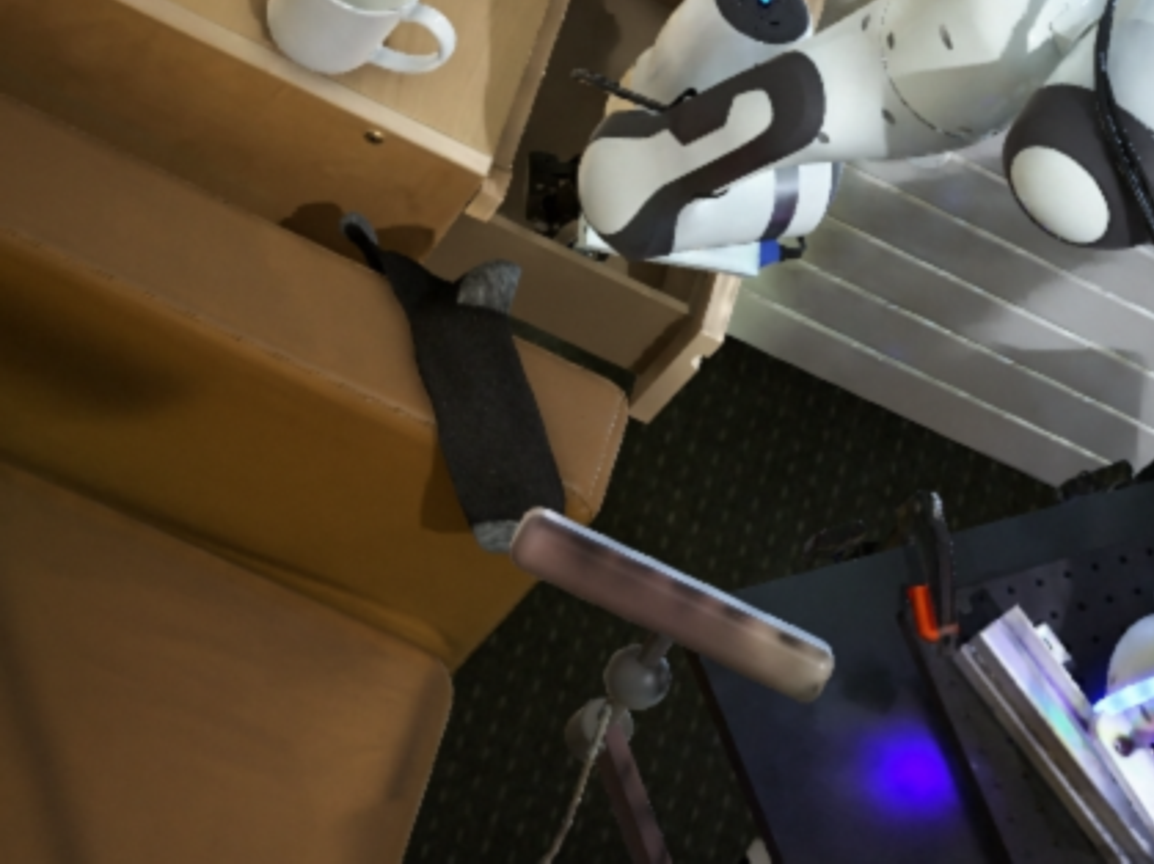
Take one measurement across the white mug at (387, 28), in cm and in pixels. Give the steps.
Physical size ≈ 13.1 cm
Endpoints: (269, 28), (454, 28)
Size in the image = 454 - 269 = 185 px
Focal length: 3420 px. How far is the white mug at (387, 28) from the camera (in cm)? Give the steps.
Depth = focal length × physical size / size in the image = 3420 × 13.1 / 185 = 242.2 cm
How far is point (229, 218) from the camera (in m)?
2.318
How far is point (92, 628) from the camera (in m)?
2.419
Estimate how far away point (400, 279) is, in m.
2.348
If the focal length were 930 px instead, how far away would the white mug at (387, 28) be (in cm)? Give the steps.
Depth = focal length × physical size / size in the image = 930 × 13.1 / 185 = 65.9 cm
